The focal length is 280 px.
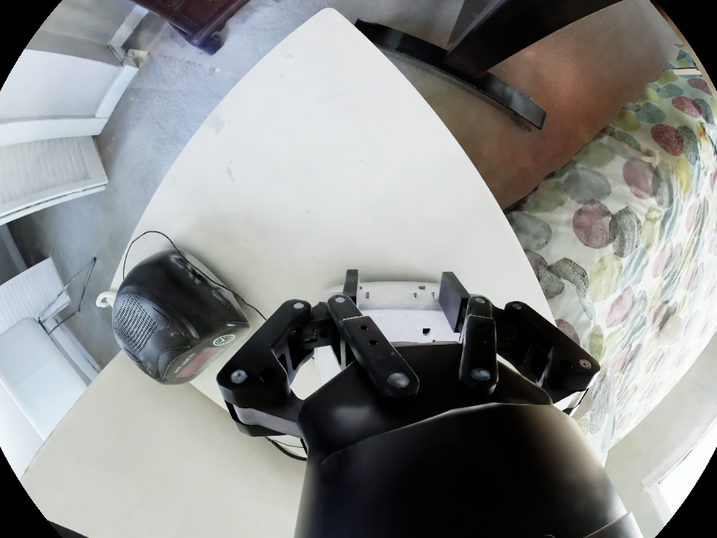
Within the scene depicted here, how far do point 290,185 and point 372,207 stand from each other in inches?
2.27

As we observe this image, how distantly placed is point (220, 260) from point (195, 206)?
0.156ft

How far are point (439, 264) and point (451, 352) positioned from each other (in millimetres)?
115

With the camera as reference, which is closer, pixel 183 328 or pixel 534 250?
pixel 183 328

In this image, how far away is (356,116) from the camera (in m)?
0.158

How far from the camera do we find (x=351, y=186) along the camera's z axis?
6.98 inches

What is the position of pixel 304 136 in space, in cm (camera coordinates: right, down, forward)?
(-3.5, -8.6, 16.4)

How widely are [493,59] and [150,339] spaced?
0.734 meters

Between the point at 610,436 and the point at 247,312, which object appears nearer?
the point at 247,312

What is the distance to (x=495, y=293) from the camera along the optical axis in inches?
8.24

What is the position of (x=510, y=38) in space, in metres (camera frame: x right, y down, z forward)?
(0.275, -0.419, 0.321)

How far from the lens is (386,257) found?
0.648ft

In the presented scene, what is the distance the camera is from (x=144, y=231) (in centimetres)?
18.9

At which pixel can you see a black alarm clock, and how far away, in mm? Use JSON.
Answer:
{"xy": [167, 318], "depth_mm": 159}

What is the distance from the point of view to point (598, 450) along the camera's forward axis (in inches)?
14.76

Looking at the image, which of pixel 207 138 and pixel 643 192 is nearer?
pixel 207 138

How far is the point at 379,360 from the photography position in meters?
0.081

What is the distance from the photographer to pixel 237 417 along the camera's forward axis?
8.1 cm
